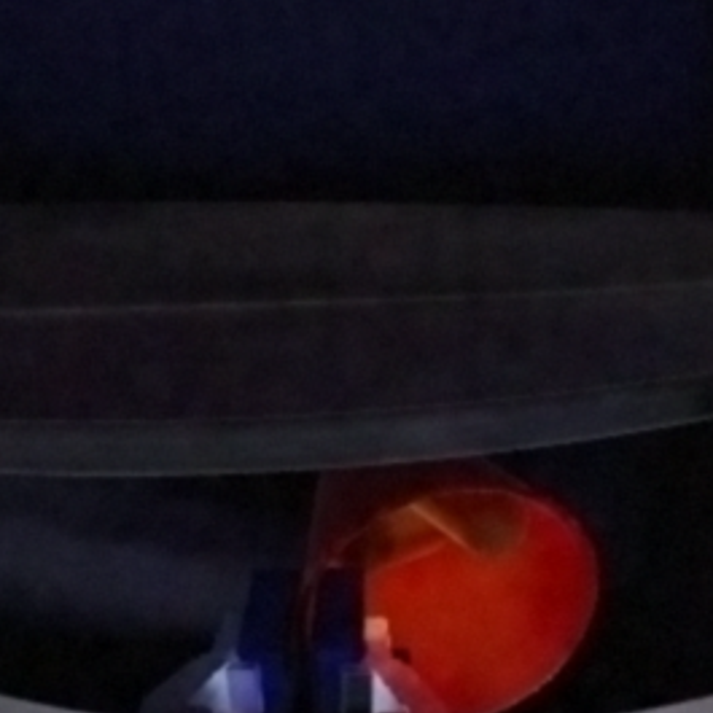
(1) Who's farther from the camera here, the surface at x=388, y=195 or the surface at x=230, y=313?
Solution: The surface at x=388, y=195.
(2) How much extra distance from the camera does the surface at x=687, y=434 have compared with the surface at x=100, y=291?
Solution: 14.6 cm.
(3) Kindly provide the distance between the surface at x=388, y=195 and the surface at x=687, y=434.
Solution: 15.4 cm.
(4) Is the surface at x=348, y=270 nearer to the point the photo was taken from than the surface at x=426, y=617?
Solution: Yes.
